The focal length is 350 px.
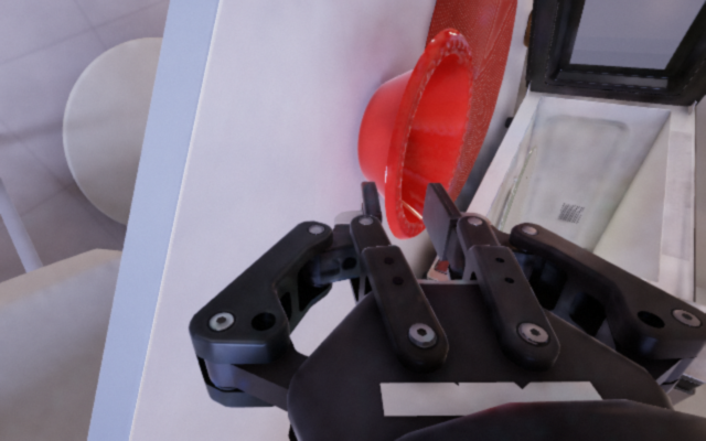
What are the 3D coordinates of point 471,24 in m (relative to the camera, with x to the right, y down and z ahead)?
(0.130, -0.214, 0.378)

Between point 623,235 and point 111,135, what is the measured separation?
105.6 centimetres

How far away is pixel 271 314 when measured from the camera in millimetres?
86

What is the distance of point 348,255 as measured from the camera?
4.89 inches

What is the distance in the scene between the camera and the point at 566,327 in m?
0.088

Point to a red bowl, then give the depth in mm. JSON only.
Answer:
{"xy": [394, 148], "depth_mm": 195}

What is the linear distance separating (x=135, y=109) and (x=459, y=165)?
70.2cm

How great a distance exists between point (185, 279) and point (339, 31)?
156 millimetres

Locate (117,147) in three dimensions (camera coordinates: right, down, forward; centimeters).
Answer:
(-51.5, -16.0, 75.4)

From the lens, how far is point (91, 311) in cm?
38.5

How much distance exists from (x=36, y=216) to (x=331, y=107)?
2.574ft

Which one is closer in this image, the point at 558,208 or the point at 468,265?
the point at 468,265

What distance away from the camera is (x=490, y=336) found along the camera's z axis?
0.083m

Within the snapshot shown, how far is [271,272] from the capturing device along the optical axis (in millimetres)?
100

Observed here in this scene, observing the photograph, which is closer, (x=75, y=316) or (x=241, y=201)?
(x=241, y=201)

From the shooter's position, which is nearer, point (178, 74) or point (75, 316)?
point (178, 74)

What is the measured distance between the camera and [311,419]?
6.6 cm

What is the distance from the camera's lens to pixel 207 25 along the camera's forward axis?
13.4 centimetres
